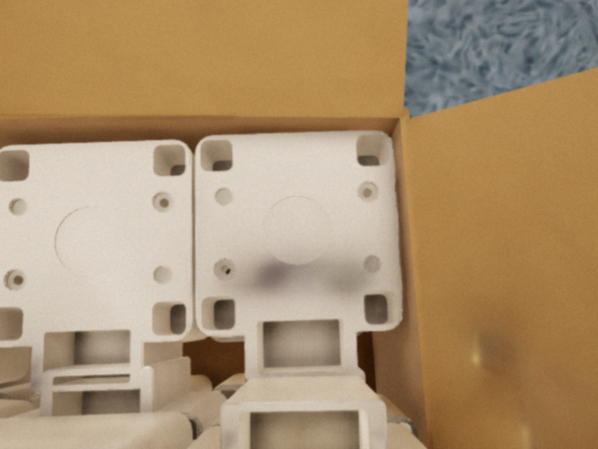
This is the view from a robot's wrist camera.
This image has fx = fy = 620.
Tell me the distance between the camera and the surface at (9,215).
18.8 cm
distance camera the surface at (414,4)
57.6 cm
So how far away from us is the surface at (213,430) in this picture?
16.9 cm
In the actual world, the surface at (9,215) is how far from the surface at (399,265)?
11.8 cm
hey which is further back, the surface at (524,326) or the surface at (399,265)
the surface at (399,265)
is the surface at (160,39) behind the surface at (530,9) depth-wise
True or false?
false
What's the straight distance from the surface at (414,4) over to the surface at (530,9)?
10.8 cm
